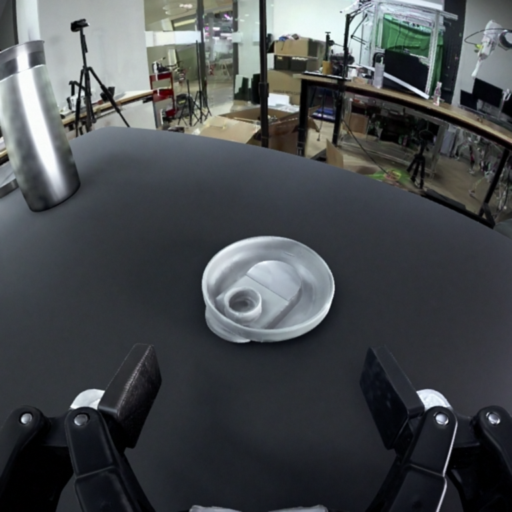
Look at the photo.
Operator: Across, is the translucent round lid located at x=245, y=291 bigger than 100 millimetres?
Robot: No
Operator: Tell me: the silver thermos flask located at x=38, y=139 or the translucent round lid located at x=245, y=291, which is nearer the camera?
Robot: The translucent round lid
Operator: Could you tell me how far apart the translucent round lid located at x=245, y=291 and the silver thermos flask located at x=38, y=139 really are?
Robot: 318 millimetres
